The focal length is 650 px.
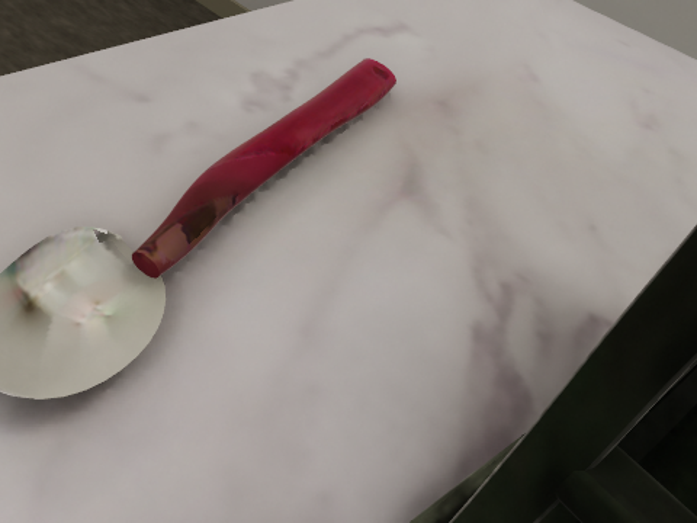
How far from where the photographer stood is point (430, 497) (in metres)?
0.19

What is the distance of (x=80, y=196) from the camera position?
24.1 centimetres

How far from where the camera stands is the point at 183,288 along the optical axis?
0.22 metres

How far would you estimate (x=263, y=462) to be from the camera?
18.4cm

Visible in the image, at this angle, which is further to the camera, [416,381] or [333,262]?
[333,262]

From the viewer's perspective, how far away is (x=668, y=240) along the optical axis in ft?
1.08

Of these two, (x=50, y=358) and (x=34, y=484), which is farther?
(x=50, y=358)

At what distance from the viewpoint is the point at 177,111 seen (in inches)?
11.75

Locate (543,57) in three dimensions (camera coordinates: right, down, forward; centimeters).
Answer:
(13.6, -14.2, 46.3)

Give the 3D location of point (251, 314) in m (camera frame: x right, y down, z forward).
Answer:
(-0.033, 0.018, 0.222)

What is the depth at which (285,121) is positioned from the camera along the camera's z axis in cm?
28.4

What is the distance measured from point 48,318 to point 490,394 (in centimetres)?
14.6

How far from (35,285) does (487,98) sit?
0.942ft

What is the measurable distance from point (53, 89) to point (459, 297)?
20.0 centimetres

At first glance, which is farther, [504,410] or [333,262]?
[333,262]

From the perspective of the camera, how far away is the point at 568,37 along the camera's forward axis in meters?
0.51

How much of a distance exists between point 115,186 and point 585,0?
1.32 metres
